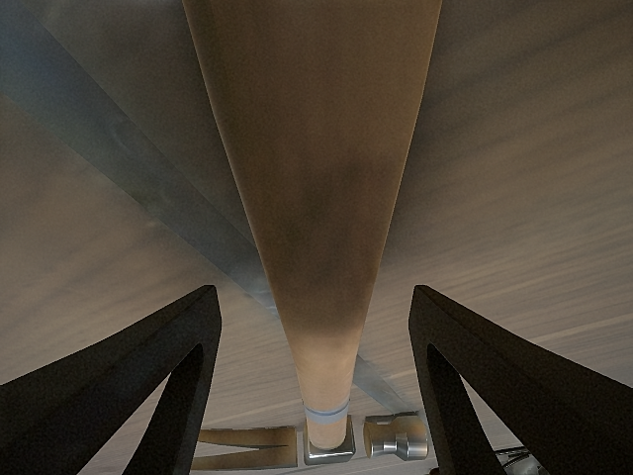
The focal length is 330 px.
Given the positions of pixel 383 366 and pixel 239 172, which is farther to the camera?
pixel 383 366

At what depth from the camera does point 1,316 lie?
4.28 inches

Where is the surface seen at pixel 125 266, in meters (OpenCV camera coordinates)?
(-0.056, 0.009, 0.096)

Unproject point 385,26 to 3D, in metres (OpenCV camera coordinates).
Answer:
(0.008, -0.023, 0.036)

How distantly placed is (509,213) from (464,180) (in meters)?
0.022

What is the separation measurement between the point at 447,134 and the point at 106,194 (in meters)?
0.079

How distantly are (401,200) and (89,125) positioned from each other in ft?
0.234

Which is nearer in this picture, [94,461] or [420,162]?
[420,162]

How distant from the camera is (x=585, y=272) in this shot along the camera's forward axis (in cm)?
12.3

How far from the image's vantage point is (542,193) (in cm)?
9.0

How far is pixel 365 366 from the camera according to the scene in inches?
6.76

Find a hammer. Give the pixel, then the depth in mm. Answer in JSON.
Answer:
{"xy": [314, 201], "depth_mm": 53}

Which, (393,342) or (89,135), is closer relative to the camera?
(89,135)

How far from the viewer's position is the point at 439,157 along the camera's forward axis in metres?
0.078

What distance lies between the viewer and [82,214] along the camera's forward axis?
0.264 ft

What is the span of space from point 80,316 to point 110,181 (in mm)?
65

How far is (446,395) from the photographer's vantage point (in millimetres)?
70

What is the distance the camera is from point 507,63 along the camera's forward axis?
0.063m
